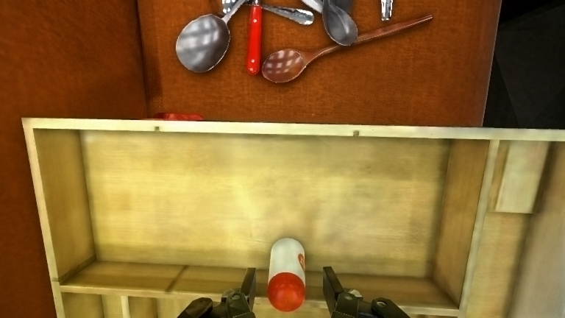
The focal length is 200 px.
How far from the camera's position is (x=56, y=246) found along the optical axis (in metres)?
0.17

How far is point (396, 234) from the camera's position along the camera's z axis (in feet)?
0.63

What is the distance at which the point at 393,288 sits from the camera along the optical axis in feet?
0.60

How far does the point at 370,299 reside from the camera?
172 mm

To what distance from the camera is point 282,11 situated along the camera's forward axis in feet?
0.88

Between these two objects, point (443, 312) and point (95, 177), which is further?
point (95, 177)

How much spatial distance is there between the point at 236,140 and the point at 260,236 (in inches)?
3.88

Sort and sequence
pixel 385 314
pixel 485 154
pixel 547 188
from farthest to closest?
pixel 547 188 > pixel 485 154 > pixel 385 314

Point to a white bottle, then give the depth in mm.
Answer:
(282,266), 160 mm

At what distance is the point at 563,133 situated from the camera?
13.9cm

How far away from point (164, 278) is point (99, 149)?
140 mm

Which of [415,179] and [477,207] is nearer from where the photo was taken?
[477,207]

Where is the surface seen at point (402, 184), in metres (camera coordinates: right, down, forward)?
(0.111, 0.024, 0.184)

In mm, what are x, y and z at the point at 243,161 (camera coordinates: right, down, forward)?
(-37, 2, 188)

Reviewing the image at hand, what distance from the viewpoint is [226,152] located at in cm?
18.8

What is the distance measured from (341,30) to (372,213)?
0.785ft

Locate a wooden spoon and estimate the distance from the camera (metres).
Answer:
(282, 65), 0.281 metres

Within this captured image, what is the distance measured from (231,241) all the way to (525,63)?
3.668 ft

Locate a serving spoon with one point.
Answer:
(203, 32)

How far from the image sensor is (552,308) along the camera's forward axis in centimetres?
16.7
